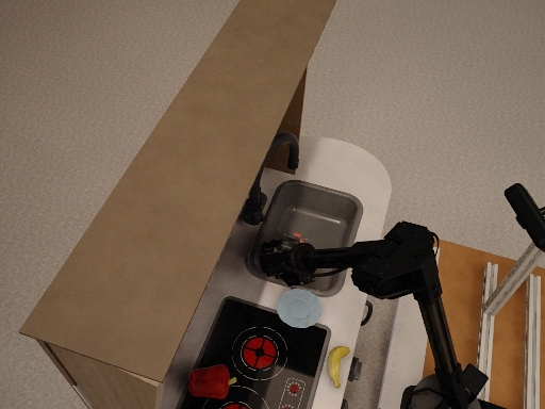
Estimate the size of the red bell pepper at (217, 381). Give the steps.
Actual span ≈ 6.8 cm
Edge pixels: (190, 381), (236, 381)
Apparent span = 236 - 190 = 46 px
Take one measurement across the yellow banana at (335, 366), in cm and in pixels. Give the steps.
Actual span ≈ 5.5 cm
Edge pixels: (331, 380), (341, 346)
Apparent span = √((341 - 331)² + (380 - 346)²) = 35 px
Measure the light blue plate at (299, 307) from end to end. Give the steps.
Actual span ≈ 7.9 cm
Edge pixels: (276, 308), (322, 308)
Apparent span = 322 - 276 = 46 px
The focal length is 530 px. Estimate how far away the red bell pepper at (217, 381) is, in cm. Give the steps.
Distance from the camera = focal length · actual span / apparent span = 530 · 6.8 / 46 = 78.3 cm
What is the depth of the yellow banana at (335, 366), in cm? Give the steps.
Distance from the camera = focal length · actual span / apparent span = 530 · 5.5 / 35 = 83.3 cm
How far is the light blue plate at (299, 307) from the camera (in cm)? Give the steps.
Distance from the camera = focal length · actual span / apparent span = 530 · 7.9 / 46 = 91.0 cm
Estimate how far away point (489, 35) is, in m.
2.410
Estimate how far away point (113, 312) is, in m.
0.442
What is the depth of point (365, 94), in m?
2.127
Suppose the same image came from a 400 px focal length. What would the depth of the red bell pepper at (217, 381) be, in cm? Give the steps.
Distance from the camera = focal length · actual span / apparent span = 400 · 6.8 / 46 = 59.1 cm
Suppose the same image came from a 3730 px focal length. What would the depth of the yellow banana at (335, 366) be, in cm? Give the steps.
Distance from the camera = focal length · actual span / apparent span = 3730 · 5.5 / 35 = 586.1 cm
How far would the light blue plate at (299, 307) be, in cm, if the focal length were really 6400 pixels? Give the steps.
Distance from the camera = focal length · actual span / apparent span = 6400 · 7.9 / 46 = 1099.1 cm
